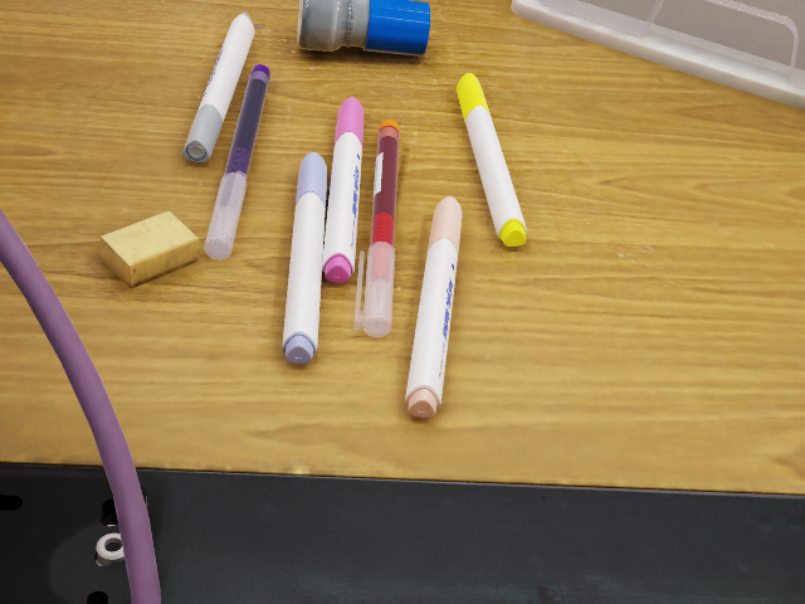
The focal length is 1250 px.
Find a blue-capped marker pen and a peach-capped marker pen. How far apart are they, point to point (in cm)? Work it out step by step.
Blue-capped marker pen: pixel (299, 296), depth ≈ 47.6 cm
Peach-capped marker pen: pixel (434, 361), depth ≈ 45.8 cm
Offset across the image ≈ 5.6 cm
Depth offset = 47.6 − 45.8 = 1.8 cm
Distance = √(offset across the image² + depth offset²) = √(5.6² + 1.8²) = 5.9 cm
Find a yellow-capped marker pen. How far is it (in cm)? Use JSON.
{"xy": [486, 142], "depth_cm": 57.2}
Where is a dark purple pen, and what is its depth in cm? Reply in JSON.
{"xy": [243, 155], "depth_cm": 54.8}
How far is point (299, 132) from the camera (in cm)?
58.4
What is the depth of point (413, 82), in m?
0.630
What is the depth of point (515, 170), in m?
0.581
